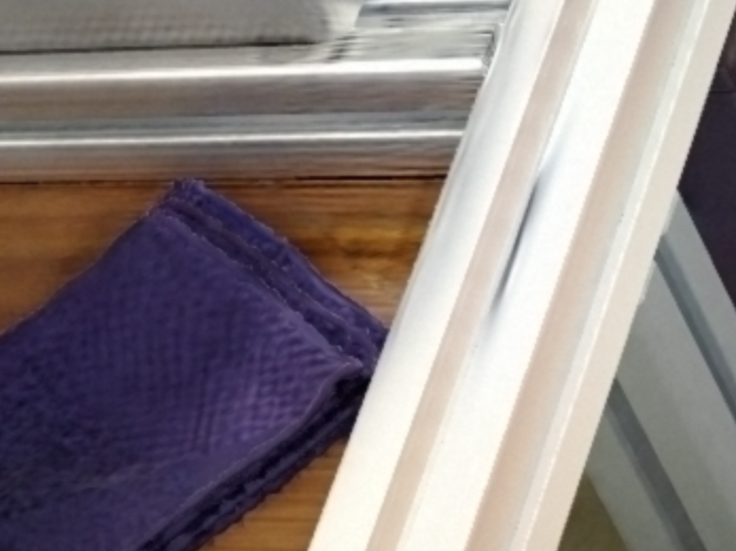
Let me know the depth of the purple towel near (83, 395).
Roughly 104.0 centimetres
If I'm looking through this camera, how far away is the point at (242, 219)?
Roughly 105.4 centimetres
Estimate how far from the lens the point at (259, 274) is.
Roughly 104.2 centimetres
Can you estimate how far the point at (85, 435) is from the point at (240, 354)?
Roughly 4.3 centimetres
how far between the purple towel near (83, 395) and the point at (102, 278)
Roughly 3.4 centimetres
depth of the point at (102, 278)
Roughly 105.8 centimetres
